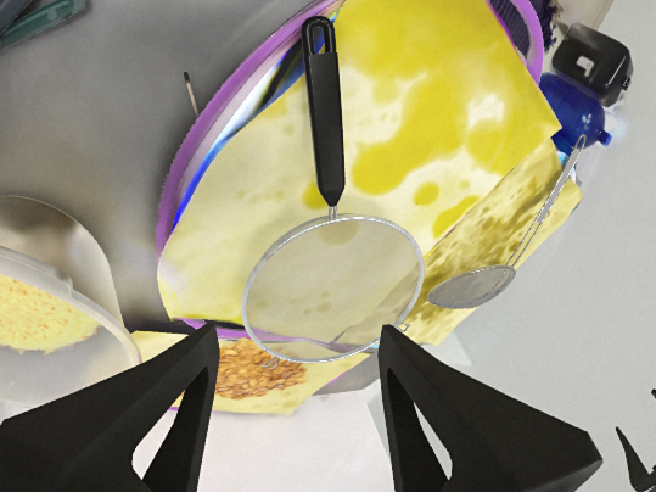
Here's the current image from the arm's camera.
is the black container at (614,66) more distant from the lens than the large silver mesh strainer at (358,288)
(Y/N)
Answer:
Y
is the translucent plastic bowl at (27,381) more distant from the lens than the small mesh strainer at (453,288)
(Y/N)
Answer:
N
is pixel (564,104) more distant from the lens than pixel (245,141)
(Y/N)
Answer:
Y
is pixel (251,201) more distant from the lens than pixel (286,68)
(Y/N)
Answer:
Y
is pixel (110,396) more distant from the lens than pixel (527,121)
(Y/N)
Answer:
N
